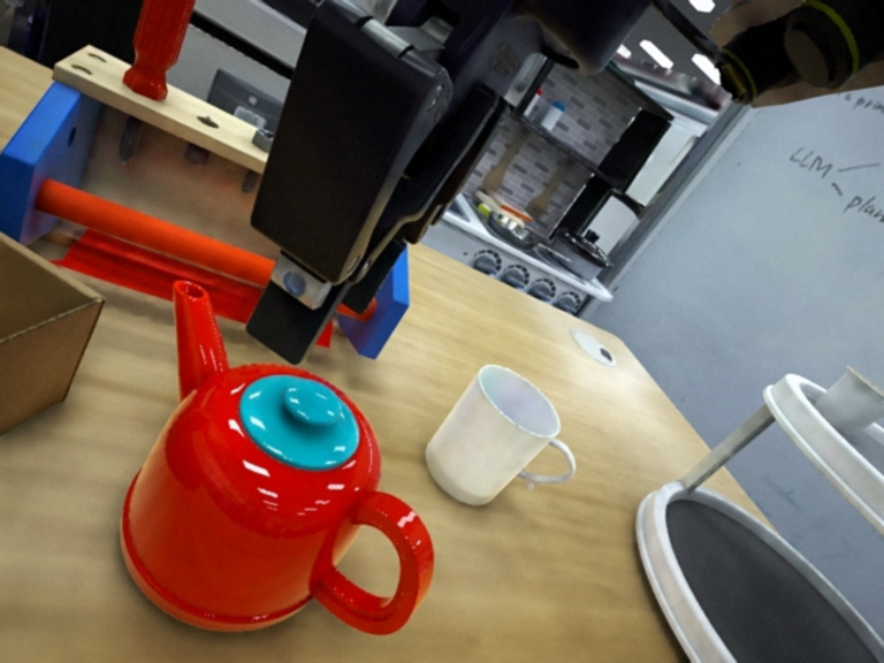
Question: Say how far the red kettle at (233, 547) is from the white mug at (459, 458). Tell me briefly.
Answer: Close to 19.2 cm.

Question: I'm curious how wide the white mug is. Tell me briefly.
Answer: Approximately 9.3 cm.

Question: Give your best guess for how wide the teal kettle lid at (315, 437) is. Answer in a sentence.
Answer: It's about 5.5 cm across.

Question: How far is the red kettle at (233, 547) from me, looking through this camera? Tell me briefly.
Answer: 20.1 cm from the camera.

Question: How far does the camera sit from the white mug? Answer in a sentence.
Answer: The camera is 36.8 cm from the white mug.

